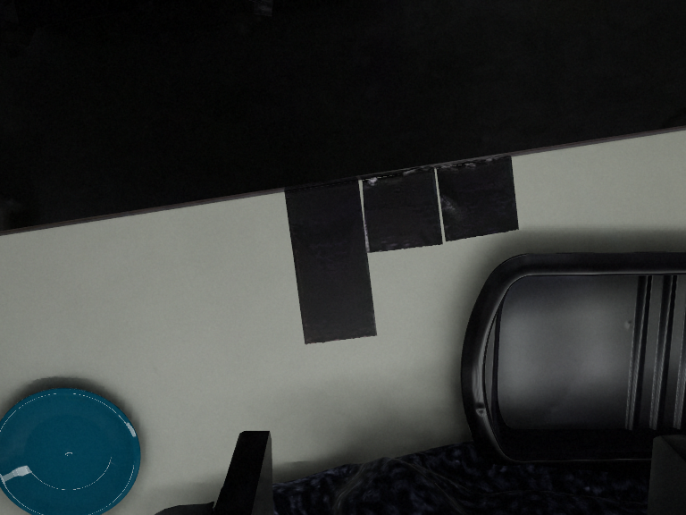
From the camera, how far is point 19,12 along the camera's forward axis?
43.41 inches

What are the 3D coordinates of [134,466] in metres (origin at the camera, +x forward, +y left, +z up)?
(0.519, 0.144, -0.144)

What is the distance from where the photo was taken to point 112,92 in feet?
3.99

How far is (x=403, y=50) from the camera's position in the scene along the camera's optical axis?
1.23 meters

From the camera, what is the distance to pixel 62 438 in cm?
51.4

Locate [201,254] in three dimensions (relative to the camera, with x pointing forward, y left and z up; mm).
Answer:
(500, 94, 2)

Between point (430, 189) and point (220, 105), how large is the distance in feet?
2.63

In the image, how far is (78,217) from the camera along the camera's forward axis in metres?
1.25

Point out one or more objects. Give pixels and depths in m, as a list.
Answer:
- blue plate (86,444): 0.517 m

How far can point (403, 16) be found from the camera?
121.8cm

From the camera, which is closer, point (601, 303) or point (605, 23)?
point (601, 303)

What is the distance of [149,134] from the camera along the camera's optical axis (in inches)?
48.51

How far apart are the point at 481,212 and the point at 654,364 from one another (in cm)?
16.5

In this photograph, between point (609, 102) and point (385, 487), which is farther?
point (609, 102)

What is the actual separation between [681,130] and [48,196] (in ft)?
3.37

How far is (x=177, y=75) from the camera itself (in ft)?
3.99

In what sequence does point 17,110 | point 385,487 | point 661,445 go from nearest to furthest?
point 661,445 → point 385,487 → point 17,110

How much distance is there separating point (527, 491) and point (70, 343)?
314 mm
